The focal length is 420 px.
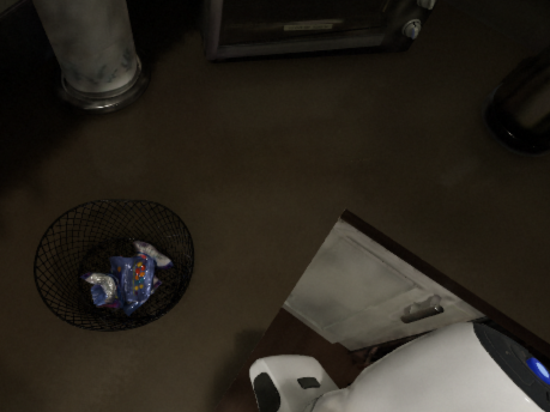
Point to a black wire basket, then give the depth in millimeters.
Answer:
(176, 301), 512 millimeters

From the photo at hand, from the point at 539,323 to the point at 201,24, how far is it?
0.79 meters

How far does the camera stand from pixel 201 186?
2.326ft

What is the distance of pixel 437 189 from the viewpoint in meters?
0.80

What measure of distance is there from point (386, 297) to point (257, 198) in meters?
0.44

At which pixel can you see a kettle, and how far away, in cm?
(538, 88), 76.9 cm

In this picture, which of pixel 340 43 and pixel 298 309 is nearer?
pixel 340 43

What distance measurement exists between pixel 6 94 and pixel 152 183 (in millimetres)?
314

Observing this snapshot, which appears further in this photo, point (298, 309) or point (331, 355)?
point (331, 355)

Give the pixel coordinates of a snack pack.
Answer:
[102, 289]

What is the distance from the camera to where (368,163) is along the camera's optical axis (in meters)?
0.80

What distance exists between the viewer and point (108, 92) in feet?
2.32

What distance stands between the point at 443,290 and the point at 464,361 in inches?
24.31

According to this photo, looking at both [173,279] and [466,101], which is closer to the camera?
[173,279]

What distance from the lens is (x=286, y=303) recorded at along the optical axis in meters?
1.41

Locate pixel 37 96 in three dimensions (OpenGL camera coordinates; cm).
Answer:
(-42.5, 19.6, -71.7)

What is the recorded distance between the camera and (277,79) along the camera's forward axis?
2.745 feet

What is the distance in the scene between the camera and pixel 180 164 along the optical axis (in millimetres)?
717

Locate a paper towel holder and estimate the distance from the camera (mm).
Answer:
(118, 102), 722 mm

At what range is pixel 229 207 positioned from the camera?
2.306ft

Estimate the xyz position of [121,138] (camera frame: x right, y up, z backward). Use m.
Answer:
(-0.270, 0.119, -0.716)
